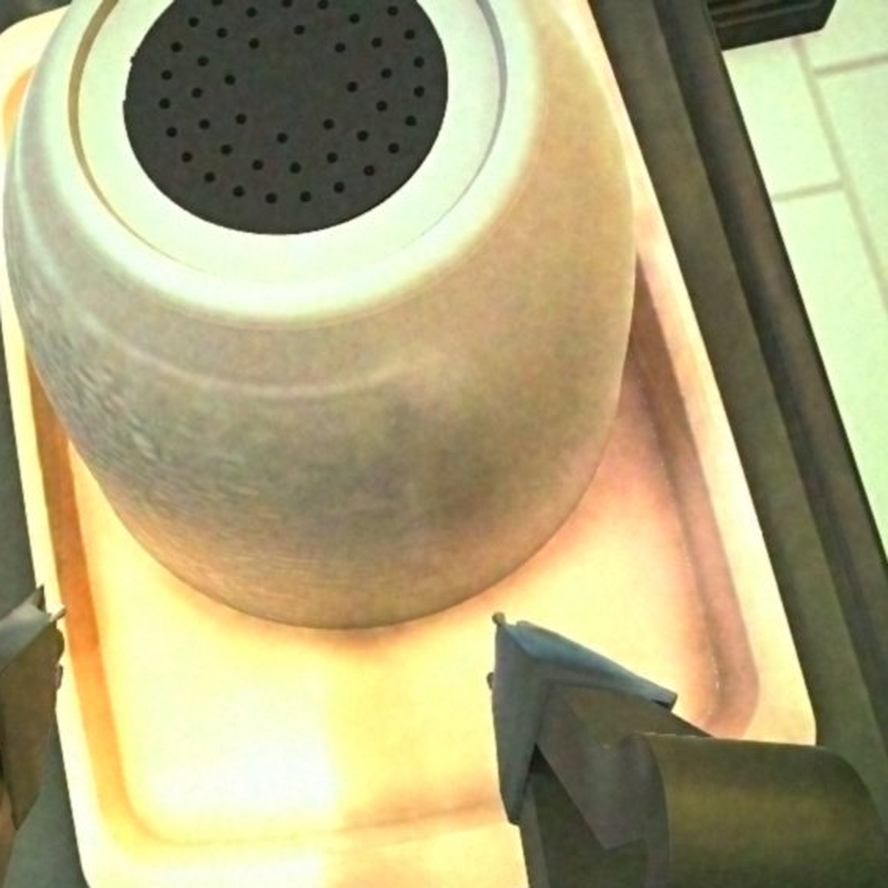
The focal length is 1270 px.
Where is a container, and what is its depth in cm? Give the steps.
Position in the image: (214, 418)
Edge pixels: (15, 315), (631, 315)
Size in pixels = 631 - 15 = 616 px
True size ≈ 10.1 cm
Depth = focal length * true size / size in pixels = 1270 * 10.1 / 616 = 20.8 cm
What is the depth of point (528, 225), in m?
0.181
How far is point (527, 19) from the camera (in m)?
0.185
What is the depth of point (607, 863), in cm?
15.5
